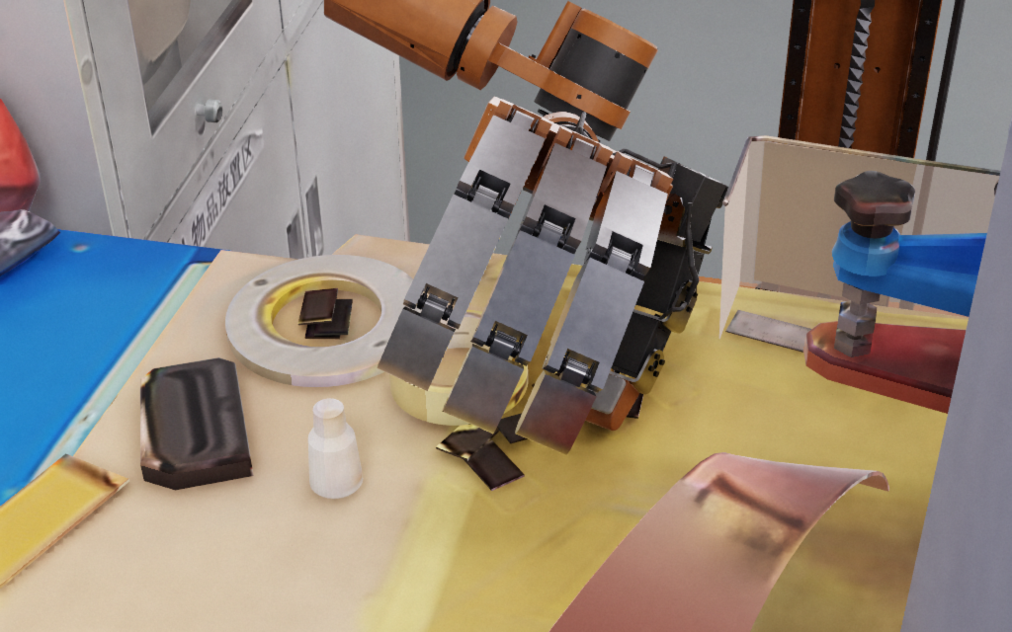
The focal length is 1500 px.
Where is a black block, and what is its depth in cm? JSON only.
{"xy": [179, 445], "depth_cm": 90.8}
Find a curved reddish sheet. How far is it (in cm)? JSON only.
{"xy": [671, 563], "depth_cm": 64.8}
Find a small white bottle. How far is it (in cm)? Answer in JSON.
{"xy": [331, 477], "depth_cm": 88.3}
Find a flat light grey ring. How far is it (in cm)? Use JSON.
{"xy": [348, 273], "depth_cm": 106.1}
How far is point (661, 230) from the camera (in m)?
0.935
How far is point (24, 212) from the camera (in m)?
1.098
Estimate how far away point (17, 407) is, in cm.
98.4
